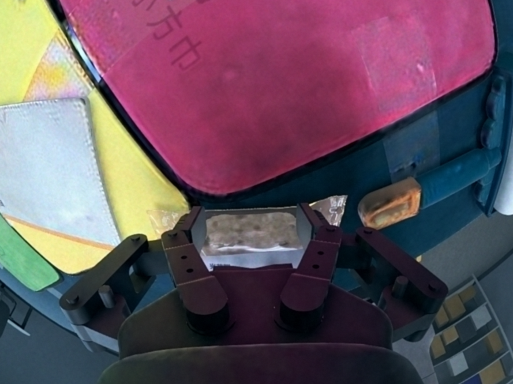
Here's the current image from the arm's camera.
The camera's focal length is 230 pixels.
Homework: in the wrist camera image, how far above or below the gripper axis is the green towel located at x=23, y=262?
Answer: Down 151 mm.
would 100 mm of forward travel leave the gripper short of the green towel located at x=23, y=262
Return a boolean.
Answer: False
How big is the sideways gap from the hand to the green towel located at x=23, y=262, and which way?
Answer: Left 411 mm.
